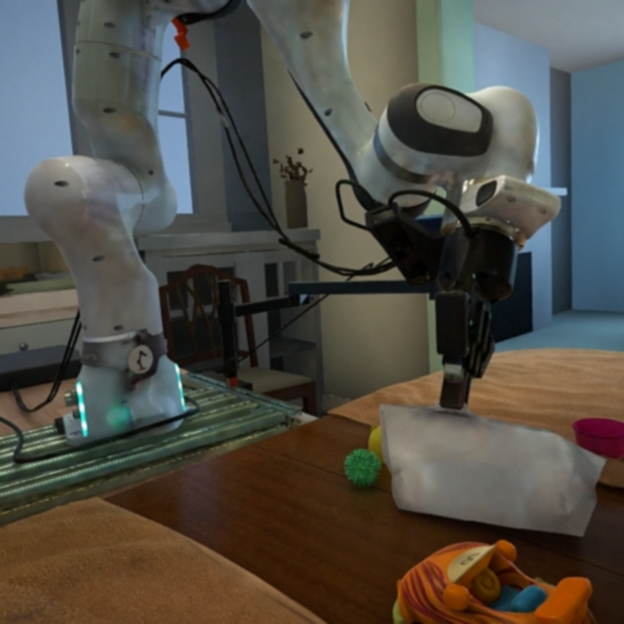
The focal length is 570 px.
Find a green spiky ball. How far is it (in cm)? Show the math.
Pixel: (362, 459)
Edge pixels: (362, 448), (362, 486)
Size in the image = 486 - 448 = 38 px
Physical size ≈ 4.0 cm
Distance from the camera = focal length * physical size / size in the image = 570 * 4.0 / 38 = 60.0 cm
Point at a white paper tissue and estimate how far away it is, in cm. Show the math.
Pixel: (459, 474)
Edge pixels: (382, 447), (595, 483)
Size in the image = sqrt((595 - 382)^2 + (483 - 447)^2) = 216 px
Physical size ≈ 18.7 cm
Distance from the camera = focal length * physical size / size in the image = 570 * 18.7 / 216 = 49.3 cm
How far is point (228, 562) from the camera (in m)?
0.476
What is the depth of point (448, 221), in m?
0.582
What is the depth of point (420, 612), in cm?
34.1
